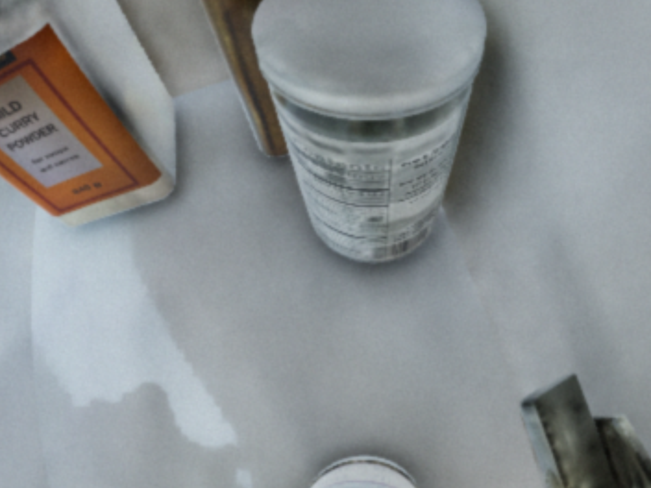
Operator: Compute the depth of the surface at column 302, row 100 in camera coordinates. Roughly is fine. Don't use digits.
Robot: nine centimetres
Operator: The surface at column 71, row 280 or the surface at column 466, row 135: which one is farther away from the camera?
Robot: the surface at column 71, row 280
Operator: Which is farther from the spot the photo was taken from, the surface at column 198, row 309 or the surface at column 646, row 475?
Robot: the surface at column 198, row 309
